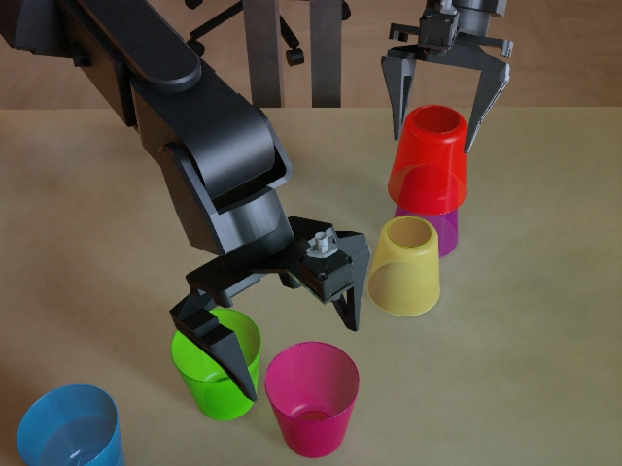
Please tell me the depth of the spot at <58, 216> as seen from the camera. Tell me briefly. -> Estimated at 33.1 inches.
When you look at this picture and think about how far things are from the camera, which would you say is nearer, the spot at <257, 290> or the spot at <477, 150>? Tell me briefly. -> Closer: the spot at <257, 290>
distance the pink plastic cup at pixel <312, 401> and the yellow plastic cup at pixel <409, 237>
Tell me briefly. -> 7.1 inches or so.
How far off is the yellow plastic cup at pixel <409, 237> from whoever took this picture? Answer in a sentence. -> The yellow plastic cup at pixel <409, 237> sits about 27.1 inches away.
